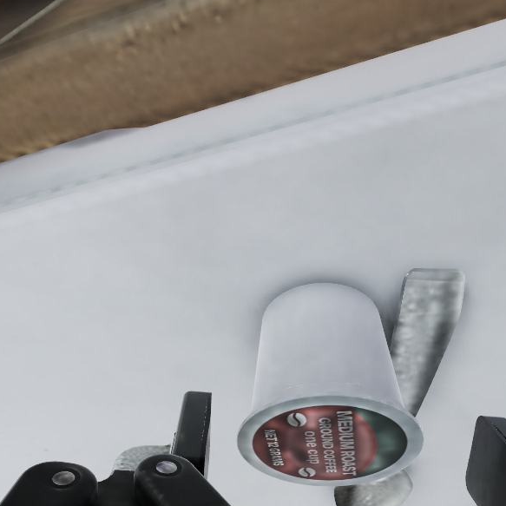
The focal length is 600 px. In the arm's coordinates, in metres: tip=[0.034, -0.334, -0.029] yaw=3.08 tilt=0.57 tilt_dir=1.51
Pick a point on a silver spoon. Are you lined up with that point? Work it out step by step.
Silver spoon: at (431, 337)
Where the gripper would land: (326, 322)
Gap right in the picture ≈ 0.032 m
Gap up in the picture ≈ 0.004 m
Picture right, in the arm's axes = (cos(yaw), sin(yaw)) = (cos(3.08), sin(3.08)) = (-0.998, 0.062)
Picture up, in the arm's axes = (-sin(yaw), cos(yaw)) = (-0.062, -0.998)
Move = gap right × picture right + gap up × picture up = 0.032 × (-0.998, 0.062) + 0.004 × (-0.062, -0.998) = (-0.032, -0.002) m
Goal = tip + move = (0.034, -0.334) + (-0.032, -0.002) = (0.002, -0.336) m
Distance to move = √((-0.032)² + (-0.002)²) = 0.032 m
Lined up (within 0.02 m)? 0.032 ≥ 0.02, so no
